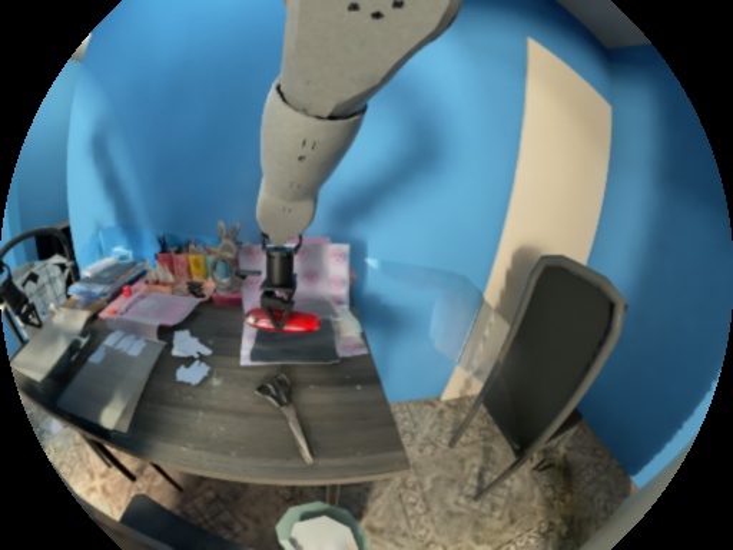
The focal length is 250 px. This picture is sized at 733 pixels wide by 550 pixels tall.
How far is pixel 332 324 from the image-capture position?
67.8 centimetres

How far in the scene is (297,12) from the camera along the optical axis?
0.297 feet

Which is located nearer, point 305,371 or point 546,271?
point 305,371

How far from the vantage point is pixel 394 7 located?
92 millimetres

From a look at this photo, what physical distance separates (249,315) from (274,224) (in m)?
0.236

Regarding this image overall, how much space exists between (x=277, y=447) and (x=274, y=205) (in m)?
0.382

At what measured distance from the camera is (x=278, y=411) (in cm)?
40.3

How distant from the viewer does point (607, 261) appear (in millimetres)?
1106

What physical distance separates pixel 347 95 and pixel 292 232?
0.284 m

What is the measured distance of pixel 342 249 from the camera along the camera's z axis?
2.319 ft

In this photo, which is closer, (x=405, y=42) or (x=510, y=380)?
(x=405, y=42)

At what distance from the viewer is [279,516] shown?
0.634 m

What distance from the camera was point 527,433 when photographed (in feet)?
2.002

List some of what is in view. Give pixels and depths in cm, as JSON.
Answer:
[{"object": "red oval case", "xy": [299, 320], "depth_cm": 52.3}]

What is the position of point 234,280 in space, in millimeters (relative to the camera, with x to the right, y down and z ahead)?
(-271, 10, 471)

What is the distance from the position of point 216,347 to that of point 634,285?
6.558 ft

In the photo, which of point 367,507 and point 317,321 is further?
point 367,507

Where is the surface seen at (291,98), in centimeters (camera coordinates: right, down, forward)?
(-6.3, -14.9, 17.1)
